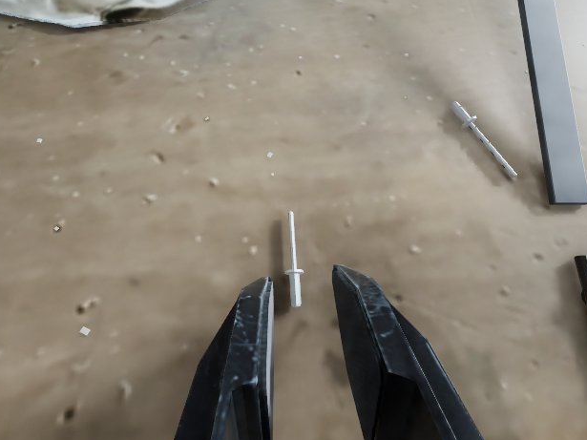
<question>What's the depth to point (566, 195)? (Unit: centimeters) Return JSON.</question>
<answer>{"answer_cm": 12.9}</answer>
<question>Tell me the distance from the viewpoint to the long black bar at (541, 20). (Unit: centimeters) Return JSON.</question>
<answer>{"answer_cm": 14.4}</answer>
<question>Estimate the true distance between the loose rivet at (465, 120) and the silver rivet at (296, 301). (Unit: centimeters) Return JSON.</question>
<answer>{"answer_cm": 12.4}</answer>
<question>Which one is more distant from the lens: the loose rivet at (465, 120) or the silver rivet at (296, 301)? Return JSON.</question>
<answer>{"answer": "loose rivet"}</answer>
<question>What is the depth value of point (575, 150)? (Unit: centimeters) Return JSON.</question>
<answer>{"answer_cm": 13.3}</answer>
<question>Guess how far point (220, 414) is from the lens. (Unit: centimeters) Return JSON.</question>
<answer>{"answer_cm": 4.5}</answer>
